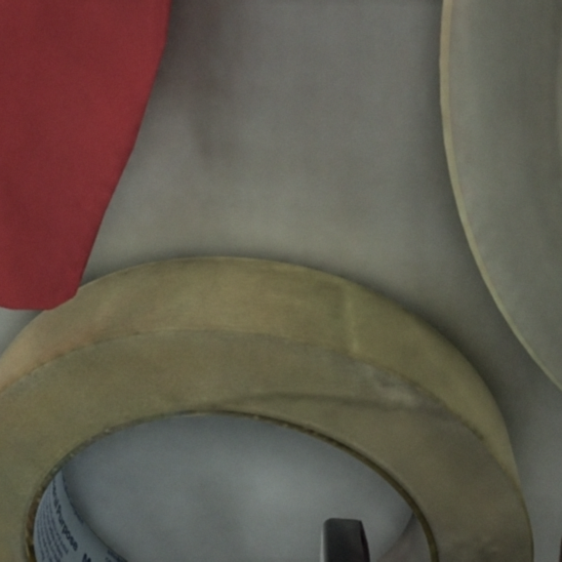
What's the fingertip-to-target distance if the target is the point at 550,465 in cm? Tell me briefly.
From the fingertips, the distance to the point at 550,465 comes to 3.5 cm.
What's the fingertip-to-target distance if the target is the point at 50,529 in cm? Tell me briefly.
From the fingertips, the distance to the point at 50,529 comes to 8.3 cm.
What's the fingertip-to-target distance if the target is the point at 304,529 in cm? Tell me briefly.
From the fingertips, the distance to the point at 304,529 comes to 4.3 cm.
